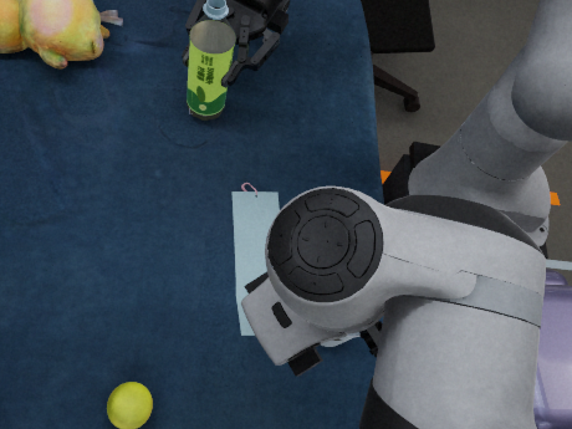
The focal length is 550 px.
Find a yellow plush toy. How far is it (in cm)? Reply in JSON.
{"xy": [61, 15], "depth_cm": 80.4}
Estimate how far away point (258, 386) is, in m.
0.677
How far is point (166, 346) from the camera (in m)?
0.685
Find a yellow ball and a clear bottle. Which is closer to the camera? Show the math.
Yellow ball: pixel (136, 404), depth ≈ 60.1 cm
Clear bottle: pixel (204, 42), depth ≈ 71.6 cm
Depths: 60.1 < 71.6
Closer: yellow ball
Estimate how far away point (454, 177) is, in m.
0.752
